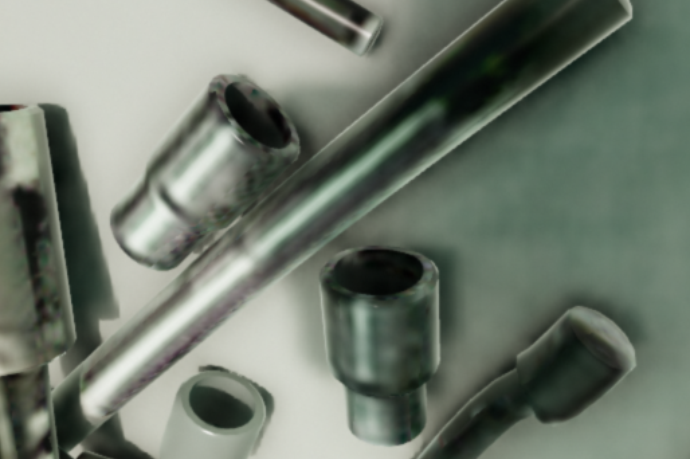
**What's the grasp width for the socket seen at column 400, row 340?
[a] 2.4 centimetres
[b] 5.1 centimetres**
a

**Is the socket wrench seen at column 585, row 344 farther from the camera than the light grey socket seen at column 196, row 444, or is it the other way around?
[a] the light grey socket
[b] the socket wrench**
a

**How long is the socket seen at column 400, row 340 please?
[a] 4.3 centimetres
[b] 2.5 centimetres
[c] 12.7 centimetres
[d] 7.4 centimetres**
a

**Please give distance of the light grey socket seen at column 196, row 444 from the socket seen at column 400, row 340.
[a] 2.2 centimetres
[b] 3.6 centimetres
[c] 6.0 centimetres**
c

